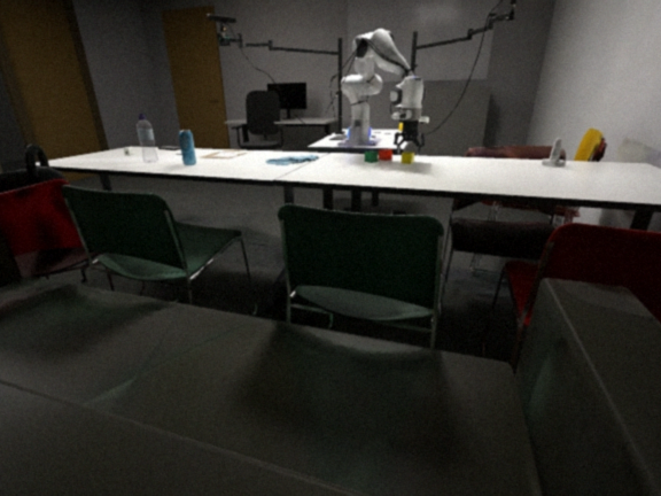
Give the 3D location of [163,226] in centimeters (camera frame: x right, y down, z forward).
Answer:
(-57.6, -7.3, 119.1)

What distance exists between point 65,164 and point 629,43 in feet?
10.796

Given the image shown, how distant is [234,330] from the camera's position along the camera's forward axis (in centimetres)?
108.3

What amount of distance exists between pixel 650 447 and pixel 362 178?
45.69 inches

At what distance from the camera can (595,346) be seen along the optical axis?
61.4 cm

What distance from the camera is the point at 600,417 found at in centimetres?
51.4

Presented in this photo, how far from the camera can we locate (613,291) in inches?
30.71

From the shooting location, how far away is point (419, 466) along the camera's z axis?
2.261 ft

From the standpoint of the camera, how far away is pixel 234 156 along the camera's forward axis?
1987 millimetres

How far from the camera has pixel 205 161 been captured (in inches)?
73.85

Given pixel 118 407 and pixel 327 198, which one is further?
pixel 327 198

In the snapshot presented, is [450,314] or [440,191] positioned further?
[450,314]

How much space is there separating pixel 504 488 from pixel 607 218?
209.9 centimetres

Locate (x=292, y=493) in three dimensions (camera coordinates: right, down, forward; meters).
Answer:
(-0.044, 0.270, 0.389)

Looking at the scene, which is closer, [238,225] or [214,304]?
[214,304]

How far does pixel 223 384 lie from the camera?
879 mm

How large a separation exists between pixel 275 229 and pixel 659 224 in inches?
93.78
